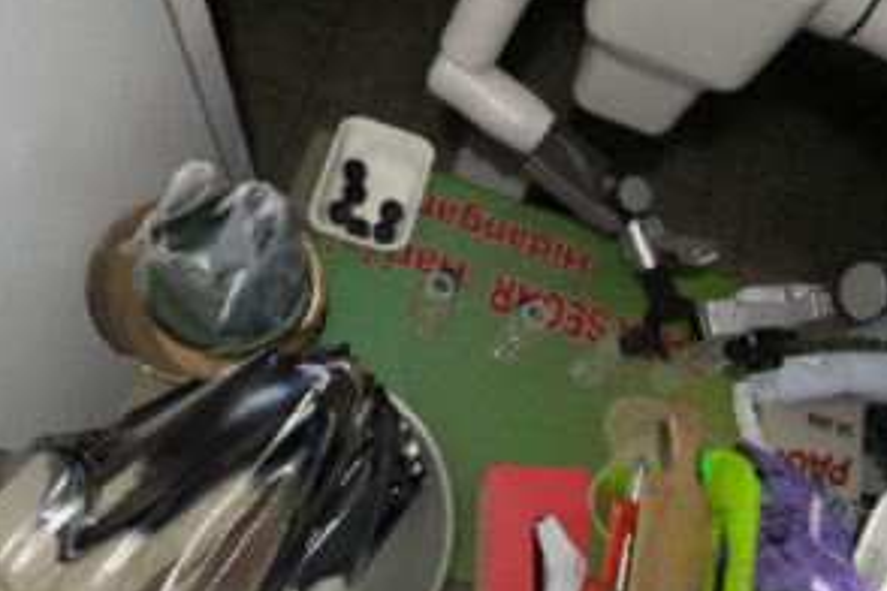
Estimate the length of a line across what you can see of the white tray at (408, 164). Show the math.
Actual size ≈ 16.1 cm
Edge pixels: (323, 170), (419, 202)
Apparent size = sqrt((419 - 323)^2 + (202 - 170)^2) = 101 px
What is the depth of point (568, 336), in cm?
107.5
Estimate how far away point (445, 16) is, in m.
2.077
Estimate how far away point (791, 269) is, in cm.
215.1
